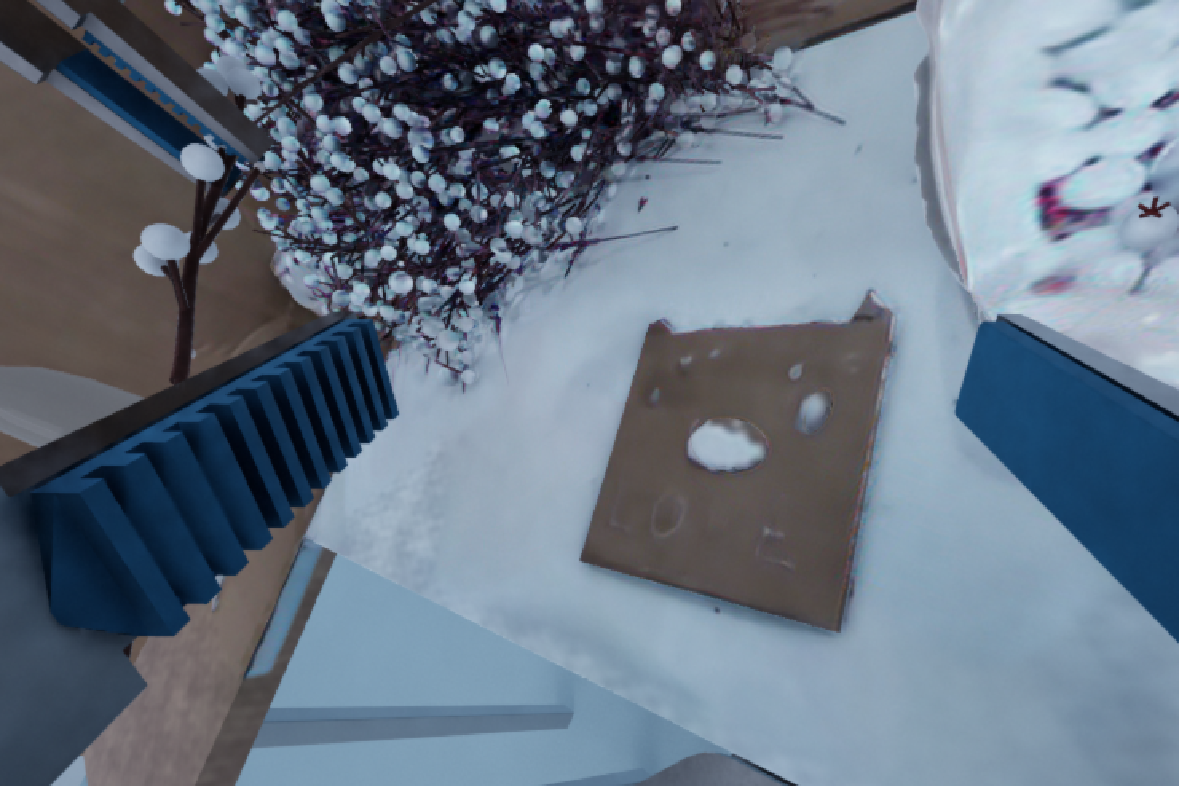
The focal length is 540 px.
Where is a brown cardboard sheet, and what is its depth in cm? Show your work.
Location: (710, 518)
Edge pixels: (709, 597), (784, 323)
Size in pixels = sqrt((784 - 709)^2 + (597 - 323)^2) = 284 px
Actual size ≈ 14.4 cm
Distance from the camera = focal length * actual size / size in pixels = 540 * 14.4 / 284 = 27.4 cm
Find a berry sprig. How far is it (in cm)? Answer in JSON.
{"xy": [337, 18], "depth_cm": 36.7}
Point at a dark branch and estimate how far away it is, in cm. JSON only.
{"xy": [211, 163], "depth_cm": 16.9}
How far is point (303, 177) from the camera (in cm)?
46.4
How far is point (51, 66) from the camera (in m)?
0.17
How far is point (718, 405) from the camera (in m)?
0.29
